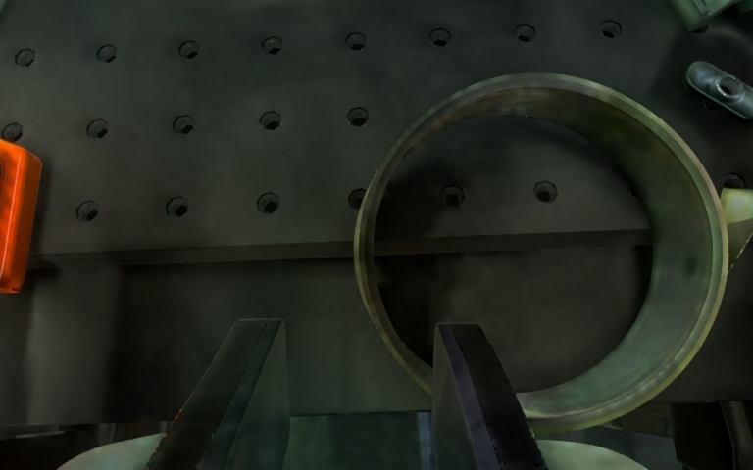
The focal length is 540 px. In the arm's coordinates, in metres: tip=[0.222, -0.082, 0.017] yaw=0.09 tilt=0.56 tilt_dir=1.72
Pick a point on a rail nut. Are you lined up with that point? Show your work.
Rail nut: pixel (704, 74)
Spot straight below the gripper: (375, 382)
Offset right in the image ~ 0.093 m
Offset up in the image ~ 0.085 m
Image right, in the arm's axes = (cos(yaw), sin(yaw)) = (cos(0.09), sin(0.09)) = (0.996, 0.090)
Image up, in the arm's axes = (-sin(yaw), cos(yaw)) = (-0.090, 0.996)
Move = offset right * image right + offset up * image up = 0.093 * (0.996, 0.090) + 0.085 * (-0.090, 0.996) = (0.085, 0.093) m
Goal = tip + move = (0.222, -0.082) + (0.085, 0.093) = (0.307, 0.011) m
Distance to move = sqrt(0.085**2 + 0.093**2) = 0.126 m
Lined up (within 0.02 m)? 0.126 >= 0.02, so no
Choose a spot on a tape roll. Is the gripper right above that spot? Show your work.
Tape roll: pixel (651, 163)
Spot straight below the gripper: (375, 382)
Offset right in the image ~ 0.068 m
Offset up in the image ~ 0.051 m
Image right, in the arm's axes = (cos(yaw), sin(yaw)) = (cos(0.09), sin(0.09)) = (0.996, 0.090)
Image up, in the arm's axes = (-sin(yaw), cos(yaw)) = (-0.090, 0.996)
Move = offset right * image right + offset up * image up = 0.068 * (0.996, 0.090) + 0.051 * (-0.090, 0.996) = (0.063, 0.057) m
Goal = tip + move = (0.222, -0.082) + (0.063, 0.057) = (0.285, -0.025) m
Distance to move = sqrt(0.063**2 + 0.057**2) = 0.085 m
Lined up (within 0.02 m)? 0.085 >= 0.02, so no
